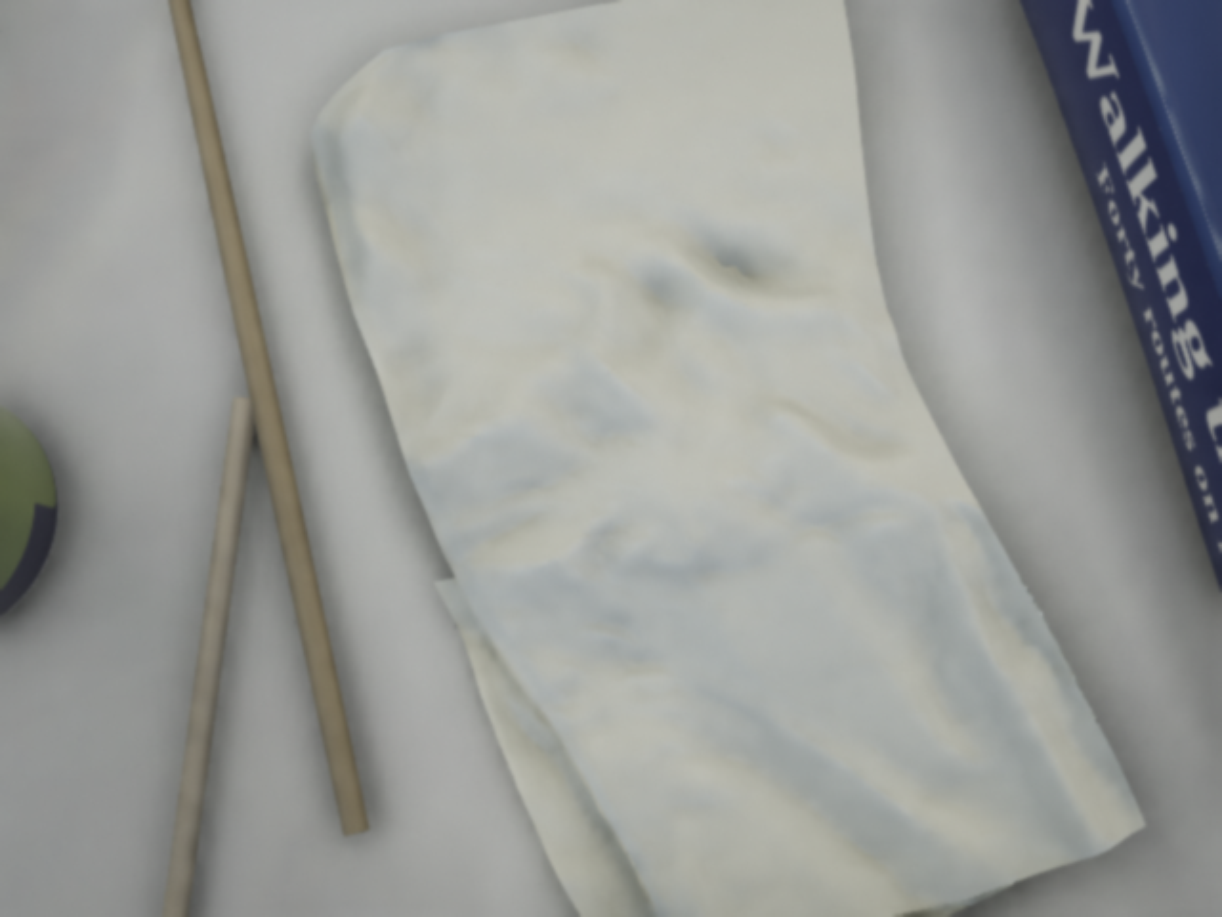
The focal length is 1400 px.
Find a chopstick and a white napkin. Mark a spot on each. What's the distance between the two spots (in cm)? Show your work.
Chopstick: pixel (178, 851), depth ≈ 26.5 cm
White napkin: pixel (650, 495), depth ≈ 25.3 cm
Difference in the image plane ≈ 11.2 cm
Depth difference = 26.5 - 25.3 = 1.2 cm
Distance = √(difference in the image plane² + depth difference²) = √(11.2² + 1.2²) = 11.3 cm
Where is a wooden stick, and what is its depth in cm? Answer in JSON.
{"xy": [231, 249], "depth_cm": 28.3}
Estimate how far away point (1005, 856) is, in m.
0.245
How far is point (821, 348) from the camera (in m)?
0.252
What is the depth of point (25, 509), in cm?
26.4
